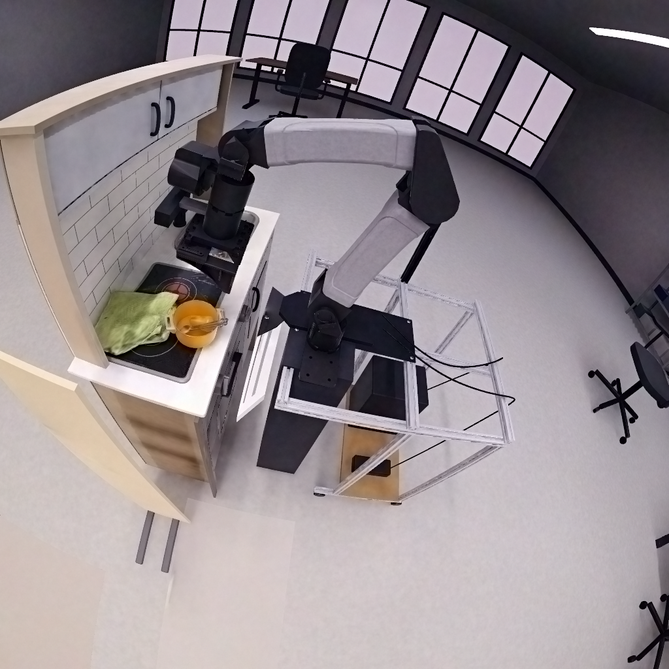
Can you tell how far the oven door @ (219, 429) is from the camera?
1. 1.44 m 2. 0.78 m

2. 0.78 m

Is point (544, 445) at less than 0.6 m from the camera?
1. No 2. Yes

1. No

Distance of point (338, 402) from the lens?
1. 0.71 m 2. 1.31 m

1. 0.71 m

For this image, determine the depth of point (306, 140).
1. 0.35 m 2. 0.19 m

1. 0.35 m

